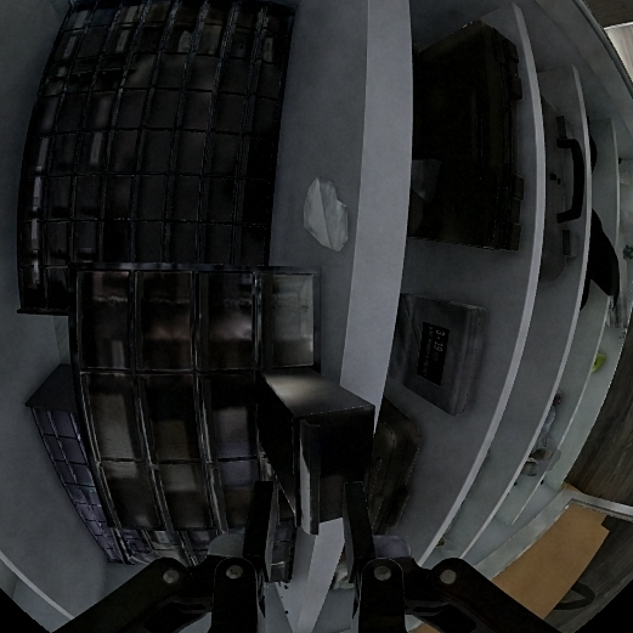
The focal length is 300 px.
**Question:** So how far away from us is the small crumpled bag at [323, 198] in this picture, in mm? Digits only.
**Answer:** 208

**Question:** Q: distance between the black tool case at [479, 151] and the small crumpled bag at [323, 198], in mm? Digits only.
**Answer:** 183

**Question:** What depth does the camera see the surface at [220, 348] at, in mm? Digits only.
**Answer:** 198

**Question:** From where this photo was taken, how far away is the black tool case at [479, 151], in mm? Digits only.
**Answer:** 239

